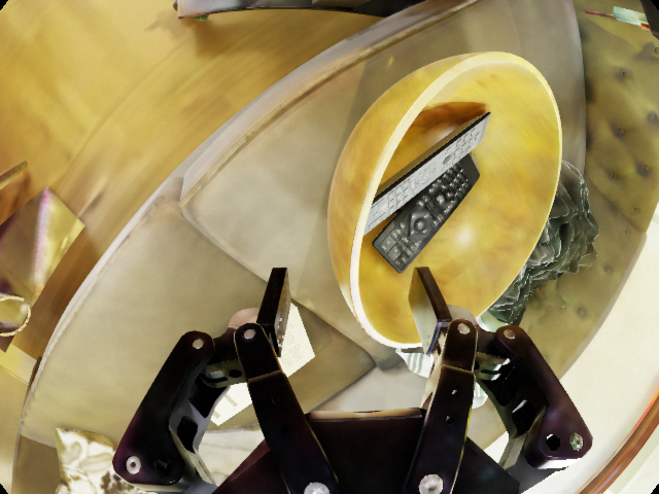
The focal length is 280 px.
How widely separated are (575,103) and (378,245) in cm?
56.6

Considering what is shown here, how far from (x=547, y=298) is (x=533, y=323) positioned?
7.2 centimetres

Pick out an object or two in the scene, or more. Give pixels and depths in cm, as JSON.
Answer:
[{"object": "black remote control", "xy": [447, 149], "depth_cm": 23.6}]

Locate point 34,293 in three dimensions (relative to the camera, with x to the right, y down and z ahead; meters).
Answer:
(-0.548, 0.087, 0.304)

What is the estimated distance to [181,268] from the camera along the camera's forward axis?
0.934 feet

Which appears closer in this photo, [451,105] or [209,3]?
[451,105]

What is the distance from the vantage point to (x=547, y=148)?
0.23 meters

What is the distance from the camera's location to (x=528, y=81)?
6.51 inches

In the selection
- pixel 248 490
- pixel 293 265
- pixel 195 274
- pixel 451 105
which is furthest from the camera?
pixel 293 265

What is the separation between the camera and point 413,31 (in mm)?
236

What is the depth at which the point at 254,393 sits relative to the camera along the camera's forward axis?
0.216 feet

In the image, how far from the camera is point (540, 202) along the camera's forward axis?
10.55 inches

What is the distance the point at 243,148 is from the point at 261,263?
136mm

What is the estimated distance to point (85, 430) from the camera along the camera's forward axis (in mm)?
336

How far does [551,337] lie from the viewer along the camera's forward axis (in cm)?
49.0

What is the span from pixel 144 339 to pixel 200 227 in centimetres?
18.0

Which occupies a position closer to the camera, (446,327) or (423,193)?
(446,327)

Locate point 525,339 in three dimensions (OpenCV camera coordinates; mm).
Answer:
(72, 34, 81)
